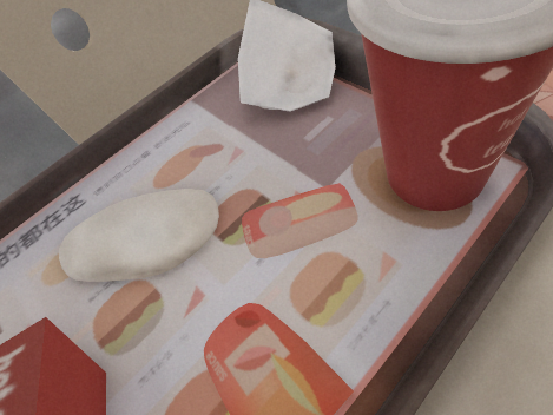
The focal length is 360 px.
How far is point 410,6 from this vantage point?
12.9 cm

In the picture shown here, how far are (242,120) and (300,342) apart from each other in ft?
0.592

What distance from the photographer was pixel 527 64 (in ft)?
0.380

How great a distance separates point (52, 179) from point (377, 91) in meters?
0.258

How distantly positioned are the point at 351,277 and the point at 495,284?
7.3cm

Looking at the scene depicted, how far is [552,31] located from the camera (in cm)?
10.3

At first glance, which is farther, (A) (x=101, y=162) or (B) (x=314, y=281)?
(A) (x=101, y=162)

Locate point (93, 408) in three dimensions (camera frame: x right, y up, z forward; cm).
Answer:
(-9.1, -10.1, 19.6)

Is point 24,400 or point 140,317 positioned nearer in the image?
point 24,400

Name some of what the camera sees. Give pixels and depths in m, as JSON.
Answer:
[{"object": "white napkin", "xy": [291, 71], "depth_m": 0.285}]

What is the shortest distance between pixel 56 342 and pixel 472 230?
22.9cm

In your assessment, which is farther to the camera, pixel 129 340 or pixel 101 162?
pixel 101 162

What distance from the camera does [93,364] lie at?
209mm

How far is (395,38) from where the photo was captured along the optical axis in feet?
0.391

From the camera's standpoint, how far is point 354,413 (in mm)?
170

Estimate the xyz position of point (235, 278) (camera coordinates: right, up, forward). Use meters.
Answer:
(-0.024, -0.042, 0.222)

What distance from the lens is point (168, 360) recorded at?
207mm

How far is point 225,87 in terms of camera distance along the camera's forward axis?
0.327 meters
